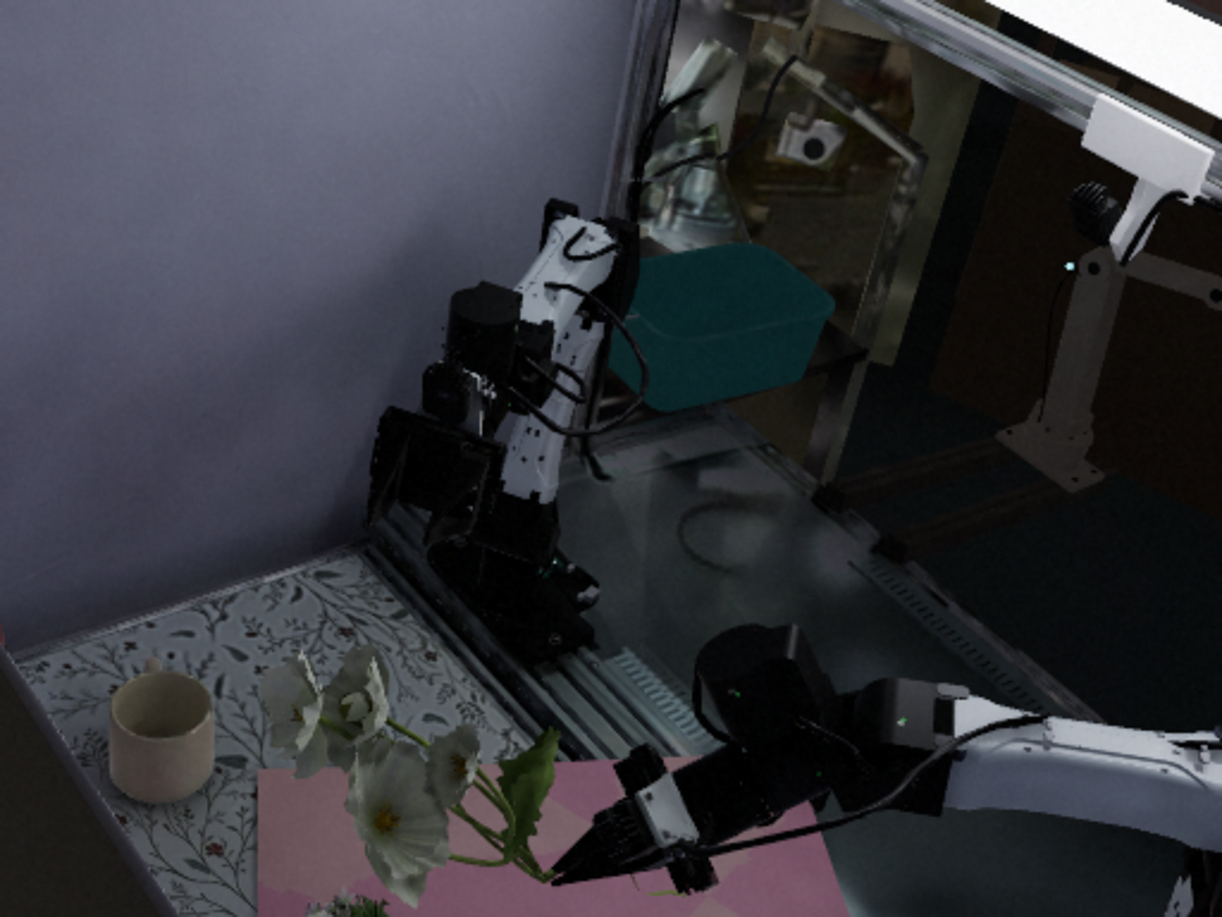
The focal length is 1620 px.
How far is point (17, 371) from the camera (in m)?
1.48
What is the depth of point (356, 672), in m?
0.92
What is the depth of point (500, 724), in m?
1.62
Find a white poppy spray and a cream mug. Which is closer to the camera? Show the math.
White poppy spray: pixel (404, 813), depth ≈ 90.9 cm
Cream mug: pixel (149, 755), depth ≈ 142.4 cm
Comparison: 90.9 < 142.4
Closer to the camera: white poppy spray
